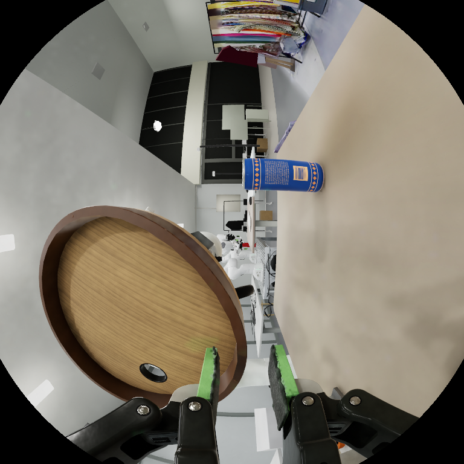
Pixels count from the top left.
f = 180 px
The horizontal offset in the image from the tool tip to the surface at (362, 203) is 138mm to the right.
In the wrist camera image, pointing straight at the surface at (362, 203) requires the gripper to move up.
For the tool tip to get to the surface at (362, 111), move it 137mm to the right, 206mm up and 61mm forward.
